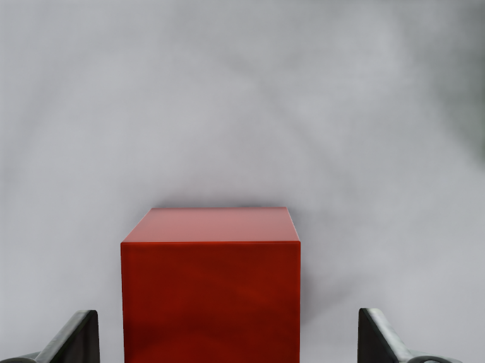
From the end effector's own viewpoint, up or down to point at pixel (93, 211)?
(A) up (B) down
A
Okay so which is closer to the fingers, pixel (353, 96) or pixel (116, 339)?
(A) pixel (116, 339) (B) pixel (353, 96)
A
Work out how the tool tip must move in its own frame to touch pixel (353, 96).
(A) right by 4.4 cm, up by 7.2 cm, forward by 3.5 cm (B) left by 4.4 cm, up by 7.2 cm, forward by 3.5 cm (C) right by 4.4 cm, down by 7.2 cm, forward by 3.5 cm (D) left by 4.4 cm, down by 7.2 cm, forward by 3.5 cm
A
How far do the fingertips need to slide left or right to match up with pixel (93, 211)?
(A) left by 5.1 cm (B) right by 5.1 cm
A
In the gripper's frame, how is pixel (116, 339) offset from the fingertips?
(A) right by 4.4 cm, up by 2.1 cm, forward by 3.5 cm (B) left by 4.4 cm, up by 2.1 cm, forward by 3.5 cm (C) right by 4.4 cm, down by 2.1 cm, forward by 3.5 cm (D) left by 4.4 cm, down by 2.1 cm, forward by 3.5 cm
D
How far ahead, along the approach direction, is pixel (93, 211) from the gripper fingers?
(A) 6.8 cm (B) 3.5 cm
B
